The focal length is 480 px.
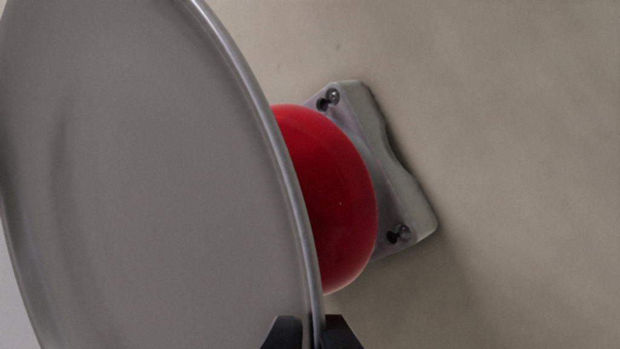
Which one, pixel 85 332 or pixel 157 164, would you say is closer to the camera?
pixel 157 164

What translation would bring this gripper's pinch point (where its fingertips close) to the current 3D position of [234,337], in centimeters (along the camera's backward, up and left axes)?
(-3.1, -0.8, 2.3)

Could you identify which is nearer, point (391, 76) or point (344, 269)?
point (344, 269)

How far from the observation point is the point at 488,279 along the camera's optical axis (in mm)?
210

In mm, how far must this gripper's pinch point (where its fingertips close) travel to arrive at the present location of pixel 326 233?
69

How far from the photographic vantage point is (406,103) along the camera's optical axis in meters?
0.219

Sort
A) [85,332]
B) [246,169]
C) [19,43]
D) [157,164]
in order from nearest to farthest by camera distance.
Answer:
[246,169]
[157,164]
[19,43]
[85,332]

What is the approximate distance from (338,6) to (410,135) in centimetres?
7.3

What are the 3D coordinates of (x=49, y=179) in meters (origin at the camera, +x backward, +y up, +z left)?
(-0.220, -0.002, 0.120)

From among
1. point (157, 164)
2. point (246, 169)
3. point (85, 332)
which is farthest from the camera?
point (85, 332)

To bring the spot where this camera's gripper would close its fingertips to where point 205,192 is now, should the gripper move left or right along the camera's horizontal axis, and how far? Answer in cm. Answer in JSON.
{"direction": "left", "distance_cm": 3.1}

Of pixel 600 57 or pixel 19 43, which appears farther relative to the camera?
pixel 19 43

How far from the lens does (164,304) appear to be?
17.3cm

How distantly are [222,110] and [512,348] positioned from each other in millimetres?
167

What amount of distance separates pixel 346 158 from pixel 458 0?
0.081 metres

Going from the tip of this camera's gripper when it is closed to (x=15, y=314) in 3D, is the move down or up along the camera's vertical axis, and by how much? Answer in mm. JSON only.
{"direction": "down", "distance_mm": 70}

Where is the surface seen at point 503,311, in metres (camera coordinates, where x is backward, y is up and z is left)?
(-0.209, -0.060, -0.085)

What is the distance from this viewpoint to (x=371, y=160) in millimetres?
208

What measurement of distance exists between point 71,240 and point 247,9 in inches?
6.03

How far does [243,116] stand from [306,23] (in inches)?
5.47

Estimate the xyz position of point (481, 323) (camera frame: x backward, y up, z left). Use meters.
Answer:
(-0.216, -0.068, -0.078)

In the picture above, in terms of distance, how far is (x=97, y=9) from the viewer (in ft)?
0.530

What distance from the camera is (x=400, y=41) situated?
21.5cm

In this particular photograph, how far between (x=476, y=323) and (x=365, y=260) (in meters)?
0.065

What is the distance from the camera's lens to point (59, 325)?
229 millimetres

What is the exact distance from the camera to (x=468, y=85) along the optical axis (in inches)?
7.87

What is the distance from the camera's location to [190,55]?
13.5 centimetres
